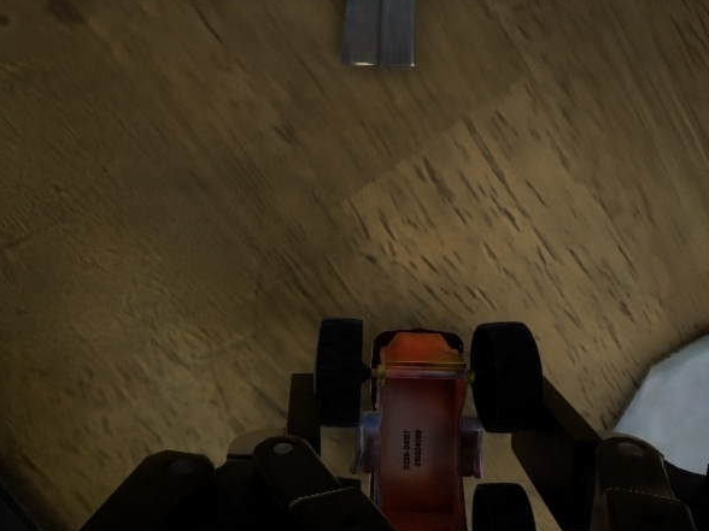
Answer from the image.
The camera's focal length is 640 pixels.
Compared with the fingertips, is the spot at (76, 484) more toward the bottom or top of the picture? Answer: Bottom
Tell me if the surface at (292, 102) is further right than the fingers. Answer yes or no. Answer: No
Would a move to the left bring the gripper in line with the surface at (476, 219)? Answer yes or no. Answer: No
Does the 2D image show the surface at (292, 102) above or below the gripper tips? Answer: Above
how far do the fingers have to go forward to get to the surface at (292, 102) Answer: Roughly 3.0 cm
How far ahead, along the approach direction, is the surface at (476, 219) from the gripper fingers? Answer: Roughly 3.0 cm
